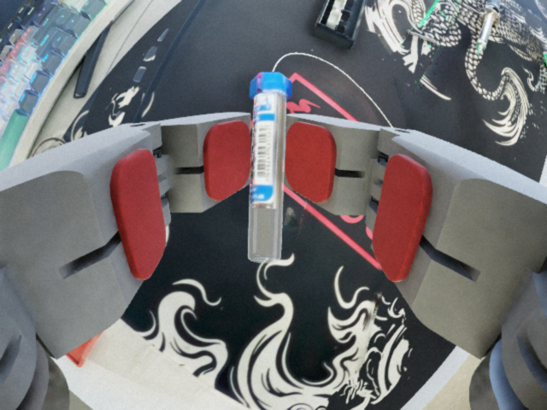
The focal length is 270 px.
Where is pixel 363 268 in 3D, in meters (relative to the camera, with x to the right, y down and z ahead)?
(0.066, 0.046, 0.182)

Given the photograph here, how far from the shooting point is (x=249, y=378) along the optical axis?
178 millimetres

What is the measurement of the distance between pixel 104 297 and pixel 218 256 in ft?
0.428

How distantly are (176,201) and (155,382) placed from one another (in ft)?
0.601

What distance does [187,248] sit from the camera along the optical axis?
175mm

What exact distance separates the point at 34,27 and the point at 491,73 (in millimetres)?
455

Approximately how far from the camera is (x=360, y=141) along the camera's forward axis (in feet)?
0.293

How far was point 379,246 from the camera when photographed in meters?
0.071

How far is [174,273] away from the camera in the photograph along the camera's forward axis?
17.4 centimetres

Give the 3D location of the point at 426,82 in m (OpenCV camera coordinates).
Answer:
(0.131, -0.105, 0.184)

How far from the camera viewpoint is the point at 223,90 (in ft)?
0.575

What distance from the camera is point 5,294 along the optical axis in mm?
24

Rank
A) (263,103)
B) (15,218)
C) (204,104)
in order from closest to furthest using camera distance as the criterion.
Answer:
(15,218), (263,103), (204,104)

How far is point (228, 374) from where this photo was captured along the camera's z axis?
0.580 ft

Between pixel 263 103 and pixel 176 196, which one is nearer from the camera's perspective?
pixel 176 196

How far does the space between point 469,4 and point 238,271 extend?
384 millimetres

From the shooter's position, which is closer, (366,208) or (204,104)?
(366,208)
